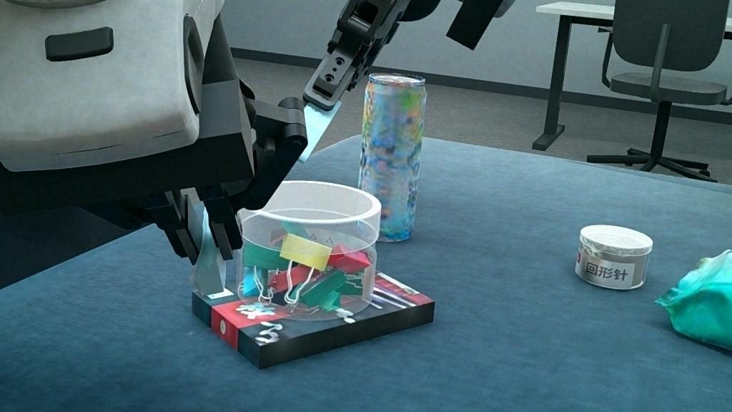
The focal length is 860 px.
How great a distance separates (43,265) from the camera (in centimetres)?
90.9

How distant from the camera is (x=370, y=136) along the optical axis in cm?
76.5

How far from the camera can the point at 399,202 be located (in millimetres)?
776

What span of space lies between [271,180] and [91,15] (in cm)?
15.2

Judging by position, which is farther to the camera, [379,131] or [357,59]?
[379,131]

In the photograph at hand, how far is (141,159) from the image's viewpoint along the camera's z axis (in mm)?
290

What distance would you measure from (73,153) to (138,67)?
0.034m

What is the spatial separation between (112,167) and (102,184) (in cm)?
1.0

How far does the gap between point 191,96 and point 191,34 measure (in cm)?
2.4

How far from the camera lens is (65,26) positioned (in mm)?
273

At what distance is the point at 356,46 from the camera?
563mm

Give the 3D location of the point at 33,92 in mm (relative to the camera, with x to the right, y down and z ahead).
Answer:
(-104, -35, 266)

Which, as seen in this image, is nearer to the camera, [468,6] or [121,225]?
[121,225]

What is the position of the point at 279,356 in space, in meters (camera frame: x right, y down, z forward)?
(-0.055, 0.096, 0.545)

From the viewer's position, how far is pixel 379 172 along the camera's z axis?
0.768 m

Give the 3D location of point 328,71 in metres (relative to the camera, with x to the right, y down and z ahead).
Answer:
(-0.024, -0.088, 0.557)

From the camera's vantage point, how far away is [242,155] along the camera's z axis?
0.295 metres

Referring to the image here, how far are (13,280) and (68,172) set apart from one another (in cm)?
71.0

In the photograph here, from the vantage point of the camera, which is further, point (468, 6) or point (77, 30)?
point (468, 6)

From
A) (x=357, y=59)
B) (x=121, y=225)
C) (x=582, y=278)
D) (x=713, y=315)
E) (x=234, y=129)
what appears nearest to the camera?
(x=234, y=129)

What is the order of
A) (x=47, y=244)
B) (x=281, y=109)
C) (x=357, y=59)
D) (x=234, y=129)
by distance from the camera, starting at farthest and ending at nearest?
(x=47, y=244) → (x=357, y=59) → (x=281, y=109) → (x=234, y=129)

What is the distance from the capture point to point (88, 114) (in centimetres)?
26.3

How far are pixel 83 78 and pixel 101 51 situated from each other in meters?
0.010
